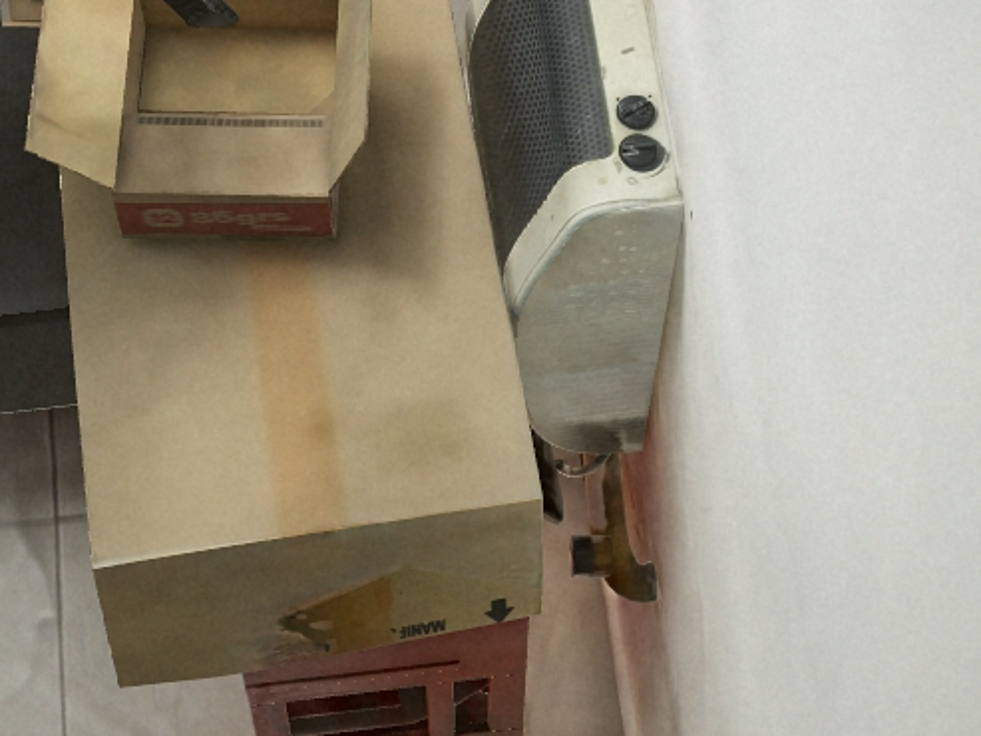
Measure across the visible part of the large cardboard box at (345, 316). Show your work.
Actual size ~ 39.9 cm
Endpoints: (73, 366), (504, 288)
Size in pixels = sqrt((504 - 73)**2 + (366 - 288)**2) = 438 px
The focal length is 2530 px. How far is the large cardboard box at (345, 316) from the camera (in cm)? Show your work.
Depth = focal length * actual size / size in pixels = 2530 * 39.9 / 438 = 230.5 cm
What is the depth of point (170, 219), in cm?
233.1
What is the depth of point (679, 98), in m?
2.154
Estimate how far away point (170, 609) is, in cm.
226.5
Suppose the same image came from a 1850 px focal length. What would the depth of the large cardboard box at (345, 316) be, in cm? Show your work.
Depth = focal length * actual size / size in pixels = 1850 * 39.9 / 438 = 168.5 cm
